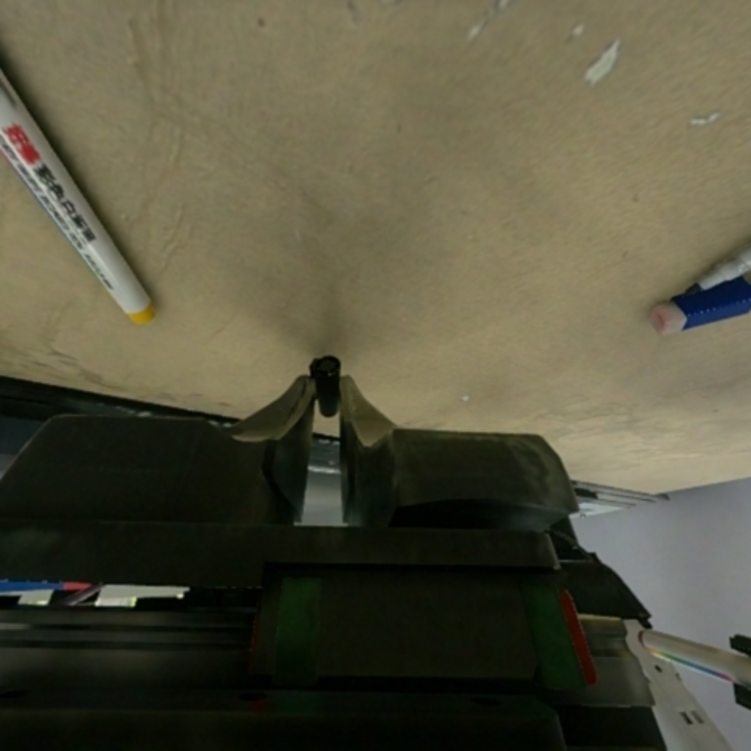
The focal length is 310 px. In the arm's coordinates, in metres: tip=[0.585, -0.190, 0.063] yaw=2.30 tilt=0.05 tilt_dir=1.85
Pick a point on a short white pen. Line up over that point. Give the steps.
Short white pen: at (748, 255)
Spot straight below the gripper: (325, 340)
Offset right in the picture ≈ 0.154 m
Offset up in the picture ≈ 0.054 m
Picture right, in the arm's axes = (cos(yaw), sin(yaw)) = (cos(2.30), sin(2.30)) = (-0.666, 0.746)
Picture up, in the arm's axes = (-sin(yaw), cos(yaw)) = (-0.746, -0.666)
Move = offset right × picture right + offset up × picture up = 0.154 × (-0.666, 0.746) + 0.054 × (-0.746, -0.666) = (-0.143, 0.079) m
Goal = tip + move = (0.585, -0.190) + (-0.143, 0.079) = (0.442, -0.111) m
Distance to move = √((-0.143)² + 0.079²) = 0.163 m
Lined up before the move (within 0.02 m)? 0.163 ≥ 0.02, so no
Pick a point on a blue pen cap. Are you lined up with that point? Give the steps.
Blue pen cap: at (662, 319)
Spot straight below the gripper: (325, 340)
Offset right in the picture ≈ 0.147 m
Offset up in the picture ≈ 0.025 m
Picture right, in the arm's axes = (cos(yaw), sin(yaw)) = (cos(2.30), sin(2.30)) = (-0.666, 0.746)
Picture up, in the arm's axes = (-sin(yaw), cos(yaw)) = (-0.746, -0.666)
Move = offset right × picture right + offset up × picture up = 0.147 × (-0.666, 0.746) + 0.025 × (-0.746, -0.666) = (-0.117, 0.093) m
Goal = tip + move = (0.585, -0.190) + (-0.117, 0.093) = (0.468, -0.097) m
Distance to move = √((-0.117)² + 0.093²) = 0.149 m
Lined up (within 0.02 m)? 0.149 ≥ 0.02, so no
